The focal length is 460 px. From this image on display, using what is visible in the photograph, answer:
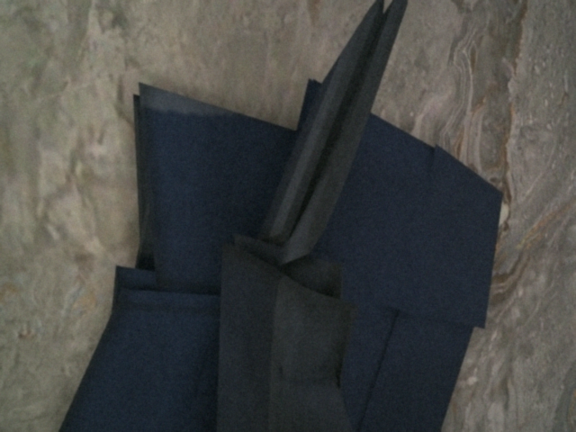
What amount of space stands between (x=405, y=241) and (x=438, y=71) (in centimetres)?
11.2

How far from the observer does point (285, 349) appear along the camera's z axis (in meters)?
0.092

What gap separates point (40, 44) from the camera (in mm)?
176

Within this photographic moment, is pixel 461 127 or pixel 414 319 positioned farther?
pixel 461 127

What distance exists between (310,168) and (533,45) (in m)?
0.247

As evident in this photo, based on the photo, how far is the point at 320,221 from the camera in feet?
0.343

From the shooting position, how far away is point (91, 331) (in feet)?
0.622

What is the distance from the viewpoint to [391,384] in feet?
0.697

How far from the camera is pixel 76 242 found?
0.185 metres

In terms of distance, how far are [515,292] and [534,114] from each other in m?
0.115

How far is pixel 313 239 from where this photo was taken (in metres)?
0.103

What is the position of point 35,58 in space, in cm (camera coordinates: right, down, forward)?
(-9.5, -6.0, 17.5)

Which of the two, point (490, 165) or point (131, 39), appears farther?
point (490, 165)

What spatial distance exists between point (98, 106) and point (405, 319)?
160 mm

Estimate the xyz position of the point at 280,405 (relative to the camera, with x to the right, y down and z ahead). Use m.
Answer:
(-0.001, 0.036, 0.088)

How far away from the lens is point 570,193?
1.041 ft

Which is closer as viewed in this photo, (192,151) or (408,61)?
(192,151)
